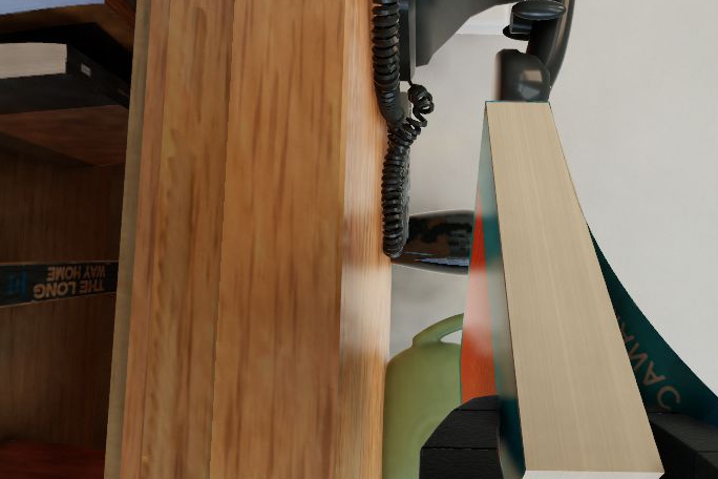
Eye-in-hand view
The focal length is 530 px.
Wrist-cam up/down from the gripper's centerline toward pixel (227, 95) ... Up.
remaining end effector advance to pixel (227, 95) ... 74 mm.
fingertip plane to pixel (295, 337) ... 58 mm.
left or right from the jaws to pixel (295, 337) ... Left.
pixel (227, 95) left-right relation to gripper ... Left.
